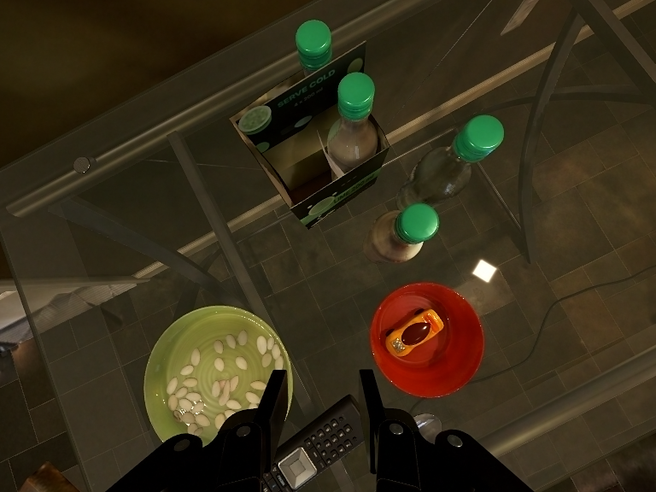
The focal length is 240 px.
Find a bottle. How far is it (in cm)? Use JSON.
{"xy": [378, 238], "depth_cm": 21.0}
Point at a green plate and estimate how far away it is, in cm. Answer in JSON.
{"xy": [226, 319], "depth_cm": 31.7}
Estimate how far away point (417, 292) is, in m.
0.306
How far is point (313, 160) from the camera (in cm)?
28.5
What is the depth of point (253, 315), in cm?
29.6
